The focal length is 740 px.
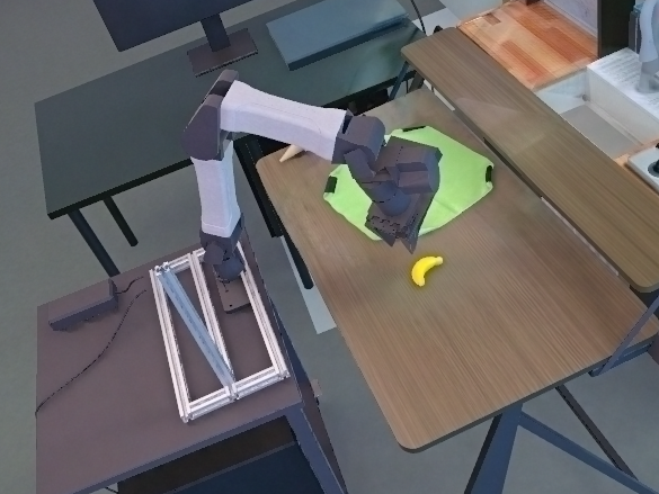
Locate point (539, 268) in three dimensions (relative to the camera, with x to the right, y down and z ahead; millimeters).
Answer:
(347, 35, 1247)

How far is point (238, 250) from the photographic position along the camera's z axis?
1412 millimetres

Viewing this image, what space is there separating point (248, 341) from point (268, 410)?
0.154 metres

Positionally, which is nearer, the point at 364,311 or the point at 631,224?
the point at 631,224

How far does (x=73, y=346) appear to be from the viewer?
143.4 cm

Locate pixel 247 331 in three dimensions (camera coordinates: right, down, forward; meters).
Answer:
(-0.151, 0.155, 1.355)

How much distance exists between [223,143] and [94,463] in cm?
57.7

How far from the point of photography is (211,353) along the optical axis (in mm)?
1196

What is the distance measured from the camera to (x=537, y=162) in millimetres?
1236

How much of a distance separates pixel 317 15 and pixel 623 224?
1.303 meters

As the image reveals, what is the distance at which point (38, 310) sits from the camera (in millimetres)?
1529

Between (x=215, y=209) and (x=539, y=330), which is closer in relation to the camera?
(x=539, y=330)

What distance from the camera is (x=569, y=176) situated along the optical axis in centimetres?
119.8

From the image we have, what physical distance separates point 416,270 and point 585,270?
0.891ft

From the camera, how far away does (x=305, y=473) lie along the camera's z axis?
1486 mm

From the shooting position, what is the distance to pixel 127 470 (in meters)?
1.213

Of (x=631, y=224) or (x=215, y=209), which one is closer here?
(x=631, y=224)
